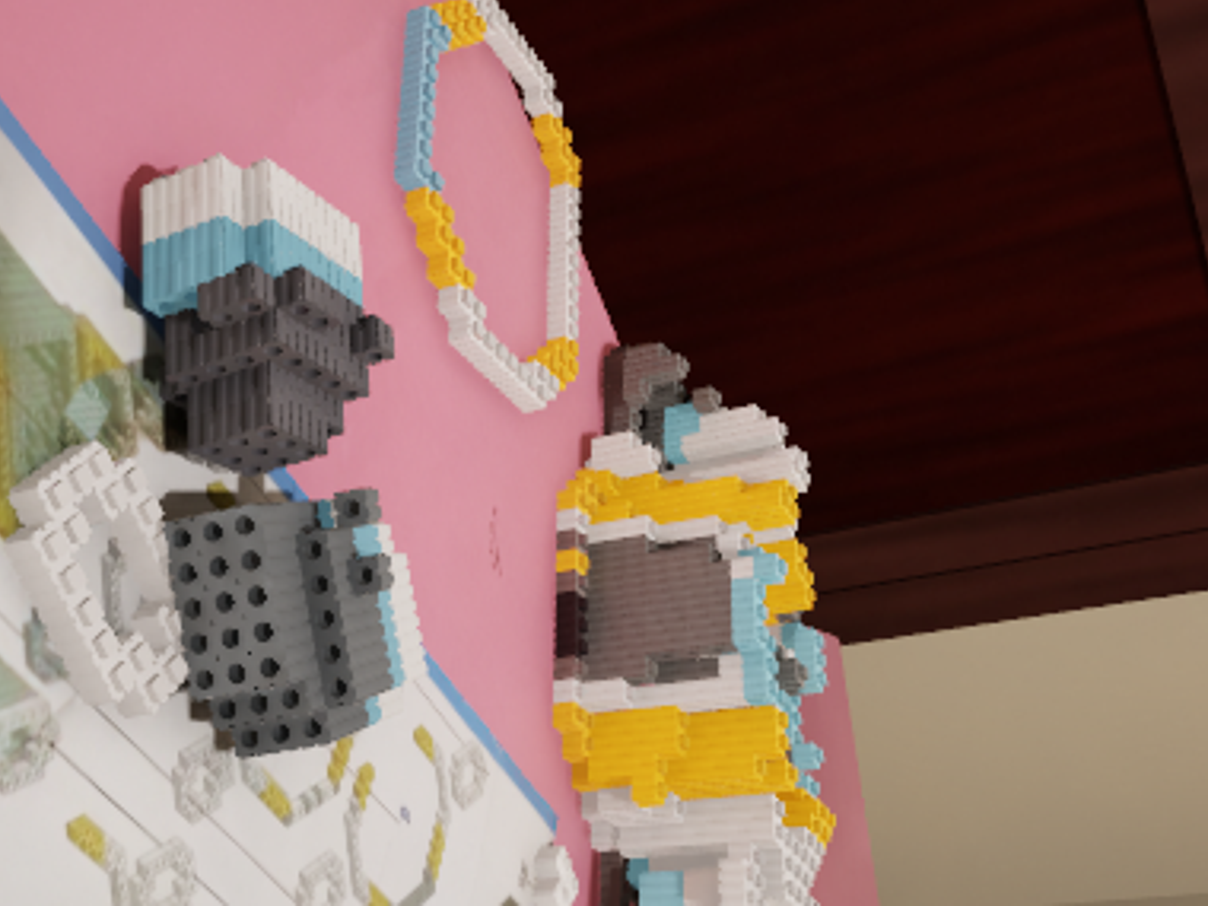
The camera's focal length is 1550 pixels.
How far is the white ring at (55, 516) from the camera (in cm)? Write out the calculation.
Actual span ≈ 4.0 cm
Edges: (47, 461), (168, 693)
Span in the image = √((168 − 47)² + (693 − 461)²) = 262 px
Distance from the camera = focal length × actual span / span in the image = 1550 × 4.0 / 262 = 23.7 cm
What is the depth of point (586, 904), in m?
0.374
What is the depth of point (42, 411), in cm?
24.0
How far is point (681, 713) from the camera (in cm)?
37.4
